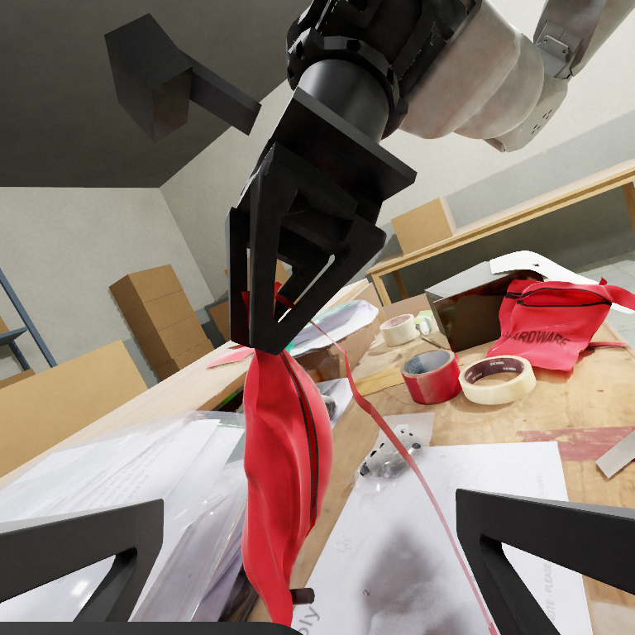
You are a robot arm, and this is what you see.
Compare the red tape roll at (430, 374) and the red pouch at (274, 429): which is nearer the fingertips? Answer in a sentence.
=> The red pouch — that one's closer.
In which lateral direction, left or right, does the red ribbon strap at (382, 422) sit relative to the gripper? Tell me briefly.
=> Right.
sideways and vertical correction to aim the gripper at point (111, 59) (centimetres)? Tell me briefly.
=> Roughly 8.5 centimetres left and 17.2 centimetres up.
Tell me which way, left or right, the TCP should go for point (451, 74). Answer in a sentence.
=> I'm going with right.
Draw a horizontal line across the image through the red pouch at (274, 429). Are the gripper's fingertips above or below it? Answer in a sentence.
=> The gripper's fingertips appear below the red pouch at (274, 429) in the image.
